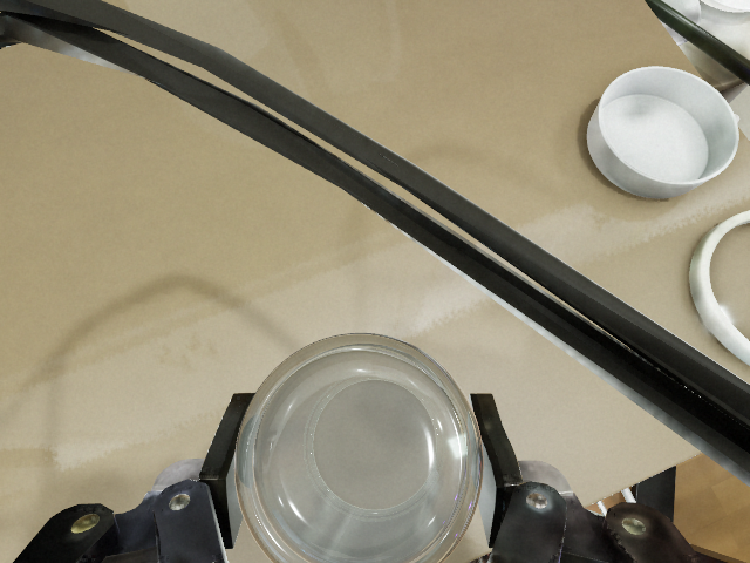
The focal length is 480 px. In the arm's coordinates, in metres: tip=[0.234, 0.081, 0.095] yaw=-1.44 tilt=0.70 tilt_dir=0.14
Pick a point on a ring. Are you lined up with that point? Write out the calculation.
Ring: at (696, 287)
Going straight down, the gripper lands at: (369, 415)
Error right in the picture ≈ 0.174 m
Error up in the picture ≈ 0.066 m
Picture right, in the arm's axes = (cos(yaw), sin(yaw)) = (cos(-1.44), sin(-1.44)) = (0.130, -0.991)
Picture up, in the arm's axes = (-sin(yaw), cos(yaw)) = (0.991, 0.130)
Move = error right * picture right + error up * picture up = 0.174 * (0.130, -0.991) + 0.066 * (0.991, 0.130) = (0.088, -0.164) m
Goal = tip + move = (0.234, 0.081) + (0.088, -0.164) = (0.322, -0.083) m
Distance to move = sqrt(0.088^2 + (-0.164)^2) = 0.186 m
Lined up (within 0.02 m)? 0.186 >= 0.02, so no
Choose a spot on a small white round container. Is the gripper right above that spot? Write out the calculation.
Small white round container: at (656, 156)
Going straight down, the gripper lands at: (369, 415)
Error right in the picture ≈ 0.168 m
Error up in the picture ≈ 0.146 m
Picture right, in the arm's axes = (cos(yaw), sin(yaw)) = (cos(-1.44), sin(-1.44)) = (0.130, -0.991)
Picture up, in the arm's axes = (-sin(yaw), cos(yaw)) = (0.991, 0.130)
Move = error right * picture right + error up * picture up = 0.168 * (0.130, -0.991) + 0.146 * (0.991, 0.130) = (0.167, -0.148) m
Goal = tip + move = (0.234, 0.081) + (0.167, -0.148) = (0.401, -0.067) m
Distance to move = sqrt(0.167^2 + (-0.148)^2) = 0.223 m
Lined up (within 0.02 m)? 0.223 >= 0.02, so no
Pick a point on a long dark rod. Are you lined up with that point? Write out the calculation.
Long dark rod: at (703, 36)
Going straight down, the gripper lands at: (369, 415)
Error right in the picture ≈ 0.262 m
Error up in the picture ≈ 0.292 m
Picture right, in the arm's axes = (cos(yaw), sin(yaw)) = (cos(-1.44), sin(-1.44)) = (0.130, -0.991)
Picture up, in the arm's axes = (-sin(yaw), cos(yaw)) = (0.991, 0.130)
Move = error right * picture right + error up * picture up = 0.262 * (0.130, -0.991) + 0.292 * (0.991, 0.130) = (0.323, -0.222) m
Goal = tip + move = (0.234, 0.081) + (0.323, -0.222) = (0.557, -0.141) m
Distance to move = sqrt(0.323^2 + (-0.222)^2) = 0.392 m
Lined up (within 0.02 m)? 0.392 >= 0.02, so no
